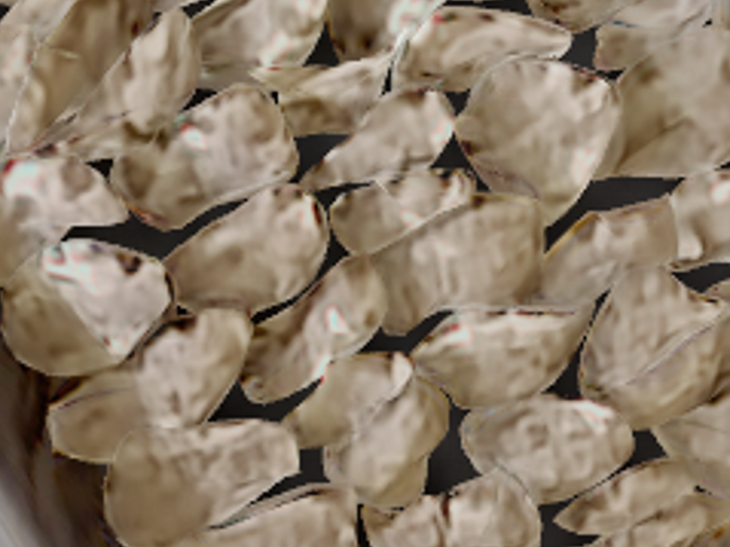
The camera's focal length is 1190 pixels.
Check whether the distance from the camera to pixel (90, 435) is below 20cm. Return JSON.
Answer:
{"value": false}
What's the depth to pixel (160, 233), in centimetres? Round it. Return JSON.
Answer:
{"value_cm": 38}
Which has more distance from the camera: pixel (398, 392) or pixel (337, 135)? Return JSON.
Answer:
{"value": "pixel (337, 135)"}
